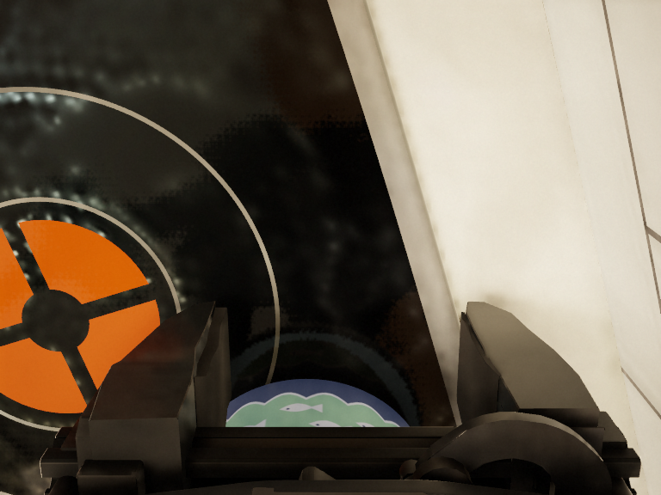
[INFO] closest to lens, the spot at column 659, row 478 or the spot at column 253, row 438: the spot at column 253, row 438
[INFO] distance camera to the spot at column 627, row 428: 18.8cm
[INFO] the spot at column 93, row 54 range from camera: 15.4cm
[INFO] viewer distance to the spot at column 246, row 421: 16.5cm
[INFO] camera depth of the spot at column 243, row 64: 15.5cm
